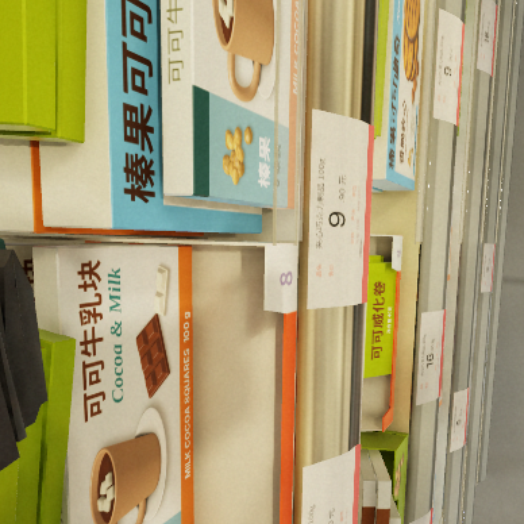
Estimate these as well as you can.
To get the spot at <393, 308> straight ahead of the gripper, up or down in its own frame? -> To aim directly at the spot at <393, 308>, the end effector must shift, in its own frame, down.
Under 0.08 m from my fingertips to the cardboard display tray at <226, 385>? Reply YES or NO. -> NO
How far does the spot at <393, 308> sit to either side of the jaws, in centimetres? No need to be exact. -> Approximately 6 cm to the right.
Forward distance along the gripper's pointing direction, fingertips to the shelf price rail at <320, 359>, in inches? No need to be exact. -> The shelf price rail at <320, 359> is 6 in ahead.
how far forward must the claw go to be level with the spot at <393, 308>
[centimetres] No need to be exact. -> Approximately 40 cm.
